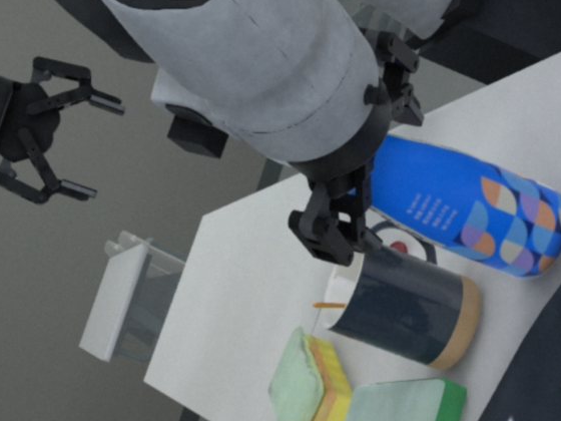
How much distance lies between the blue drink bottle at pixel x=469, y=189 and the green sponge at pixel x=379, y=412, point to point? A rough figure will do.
approx. 23 centimetres
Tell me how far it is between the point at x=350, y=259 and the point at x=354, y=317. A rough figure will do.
approx. 14 centimetres
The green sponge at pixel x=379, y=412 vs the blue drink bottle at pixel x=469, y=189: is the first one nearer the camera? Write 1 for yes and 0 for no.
0
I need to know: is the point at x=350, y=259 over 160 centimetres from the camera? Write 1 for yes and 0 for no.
0
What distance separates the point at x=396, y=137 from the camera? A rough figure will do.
approx. 74 centimetres
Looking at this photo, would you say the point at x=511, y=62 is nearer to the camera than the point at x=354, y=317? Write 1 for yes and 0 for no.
0
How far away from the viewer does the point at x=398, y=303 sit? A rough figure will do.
approx. 82 centimetres
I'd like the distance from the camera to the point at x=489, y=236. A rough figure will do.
approx. 74 centimetres
